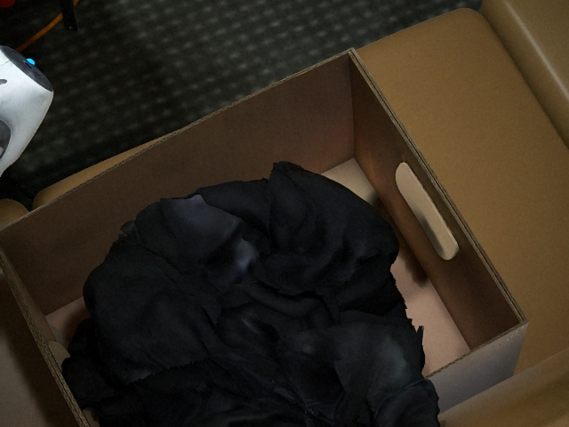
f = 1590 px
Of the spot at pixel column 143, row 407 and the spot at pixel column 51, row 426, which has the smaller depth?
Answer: The spot at pixel column 143, row 407.
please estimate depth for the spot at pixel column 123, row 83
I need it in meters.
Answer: 2.45 m.
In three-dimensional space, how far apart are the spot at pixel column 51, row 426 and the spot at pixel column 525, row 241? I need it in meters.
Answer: 0.56 m.
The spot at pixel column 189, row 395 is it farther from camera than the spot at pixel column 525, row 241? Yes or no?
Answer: No.
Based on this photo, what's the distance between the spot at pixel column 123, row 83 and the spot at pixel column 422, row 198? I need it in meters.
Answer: 1.04 m.
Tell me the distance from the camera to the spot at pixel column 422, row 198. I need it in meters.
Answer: 1.50 m.
